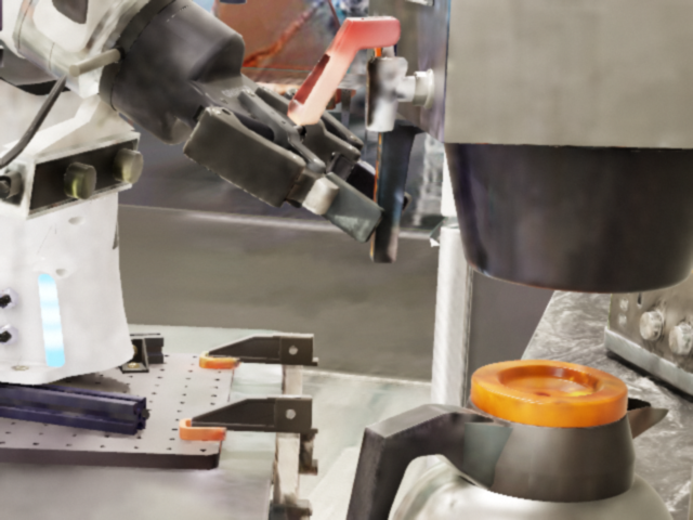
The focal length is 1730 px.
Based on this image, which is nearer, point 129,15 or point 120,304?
point 129,15

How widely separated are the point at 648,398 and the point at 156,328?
19.43 inches

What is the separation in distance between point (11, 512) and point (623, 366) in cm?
74.4

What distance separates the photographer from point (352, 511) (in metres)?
0.904

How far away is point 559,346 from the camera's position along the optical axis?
1.805 meters

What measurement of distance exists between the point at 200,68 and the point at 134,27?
42 millimetres

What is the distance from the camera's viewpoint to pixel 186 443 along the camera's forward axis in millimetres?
1332

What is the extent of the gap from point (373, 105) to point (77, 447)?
0.577m

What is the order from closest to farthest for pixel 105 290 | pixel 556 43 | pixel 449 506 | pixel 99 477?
pixel 556 43, pixel 449 506, pixel 99 477, pixel 105 290

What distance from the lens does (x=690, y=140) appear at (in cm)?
82.0

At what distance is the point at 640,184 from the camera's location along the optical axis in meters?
0.858

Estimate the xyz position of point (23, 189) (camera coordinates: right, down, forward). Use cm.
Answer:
(-17.2, -3.8, 91.9)

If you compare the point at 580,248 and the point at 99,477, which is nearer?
the point at 580,248

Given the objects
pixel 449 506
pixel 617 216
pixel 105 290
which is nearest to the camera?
pixel 617 216

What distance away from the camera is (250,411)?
1351 mm

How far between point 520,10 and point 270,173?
0.169 m

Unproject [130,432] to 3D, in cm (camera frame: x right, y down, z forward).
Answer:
(-16.8, 13.5, 134.4)

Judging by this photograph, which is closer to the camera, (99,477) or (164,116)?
(164,116)

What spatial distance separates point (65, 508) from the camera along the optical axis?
3.975 feet

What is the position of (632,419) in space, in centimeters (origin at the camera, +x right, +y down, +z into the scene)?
(16.0, 8.9, 96.1)

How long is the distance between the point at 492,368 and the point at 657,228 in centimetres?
14.3

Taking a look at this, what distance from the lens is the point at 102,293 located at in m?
1.415

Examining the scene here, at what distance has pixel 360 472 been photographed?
90.3 cm
